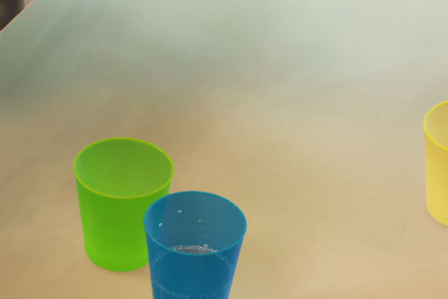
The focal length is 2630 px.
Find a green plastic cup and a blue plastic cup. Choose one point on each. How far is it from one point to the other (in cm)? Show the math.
Green plastic cup: at (114, 243), depth ≈ 196.5 cm
Blue plastic cup: at (197, 267), depth ≈ 189.0 cm
Offset across the image ≈ 6.2 cm
Depth offset = 196.5 − 189.0 = 7.5 cm
Total distance = √(offset across the image² + depth offset²) = √(6.2² + 7.5²) = 9.7 cm
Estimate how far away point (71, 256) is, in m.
2.003
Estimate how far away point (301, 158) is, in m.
2.110
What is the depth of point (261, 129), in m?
2.140
